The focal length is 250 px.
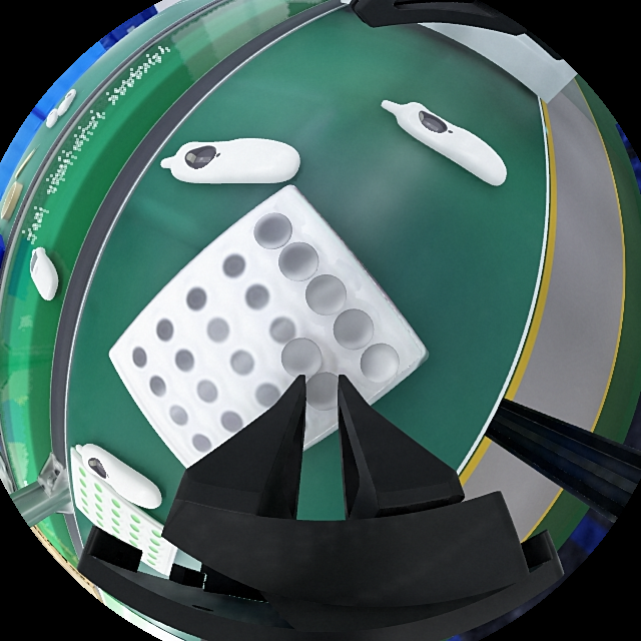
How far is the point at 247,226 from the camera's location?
119 mm

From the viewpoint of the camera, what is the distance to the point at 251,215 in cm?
11.9

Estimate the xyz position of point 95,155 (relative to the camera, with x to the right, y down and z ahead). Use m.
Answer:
(-0.292, -0.214, 0.170)

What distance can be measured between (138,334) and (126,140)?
25.4 cm

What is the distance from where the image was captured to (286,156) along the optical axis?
0.134m

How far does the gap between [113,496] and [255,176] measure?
0.322 meters

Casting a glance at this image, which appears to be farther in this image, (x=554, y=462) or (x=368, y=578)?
(x=554, y=462)

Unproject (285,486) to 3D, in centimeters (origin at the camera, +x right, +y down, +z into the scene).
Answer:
(-1.4, 6.5, 8.1)

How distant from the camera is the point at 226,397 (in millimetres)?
119

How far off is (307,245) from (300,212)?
0.78 inches

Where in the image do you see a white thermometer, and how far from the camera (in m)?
[46, 277], 0.144 m

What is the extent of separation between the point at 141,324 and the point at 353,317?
121 mm

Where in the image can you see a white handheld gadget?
(234, 161)

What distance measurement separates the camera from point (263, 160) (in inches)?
5.19

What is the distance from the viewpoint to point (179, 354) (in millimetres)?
119

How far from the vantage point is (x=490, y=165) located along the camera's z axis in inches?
5.12

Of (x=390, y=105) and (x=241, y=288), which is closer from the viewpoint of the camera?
(x=241, y=288)

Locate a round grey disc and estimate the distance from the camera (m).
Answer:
[324,399], 0.117 m

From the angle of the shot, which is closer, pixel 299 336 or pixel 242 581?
pixel 242 581

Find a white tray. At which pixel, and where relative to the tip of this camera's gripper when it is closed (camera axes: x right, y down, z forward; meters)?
(197, 337), offset (-0.066, -0.022, 0.004)

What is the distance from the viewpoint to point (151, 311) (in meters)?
0.119
